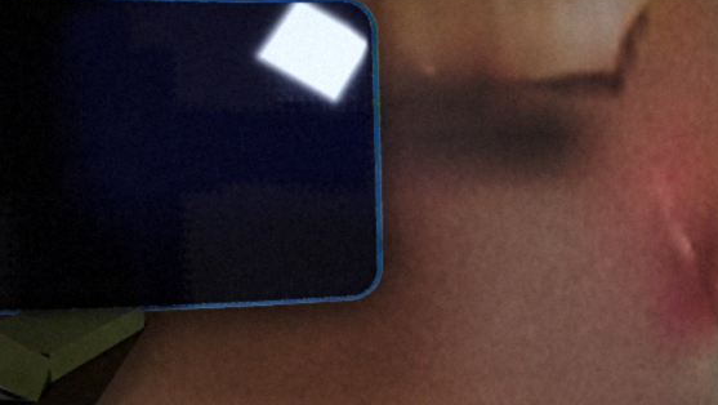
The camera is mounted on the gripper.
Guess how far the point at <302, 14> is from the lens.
It's 14.7 centimetres away.
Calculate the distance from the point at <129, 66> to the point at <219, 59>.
About 2.2 centimetres.
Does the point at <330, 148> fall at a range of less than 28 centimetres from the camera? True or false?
True
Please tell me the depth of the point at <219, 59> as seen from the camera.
Approximately 14.7 centimetres.
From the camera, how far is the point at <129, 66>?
I'd estimate 14.5 centimetres.
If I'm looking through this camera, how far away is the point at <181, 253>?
Looks like 15.0 centimetres.
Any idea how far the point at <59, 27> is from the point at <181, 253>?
6.1 centimetres or so.
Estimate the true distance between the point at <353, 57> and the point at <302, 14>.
Just about 1.6 centimetres.
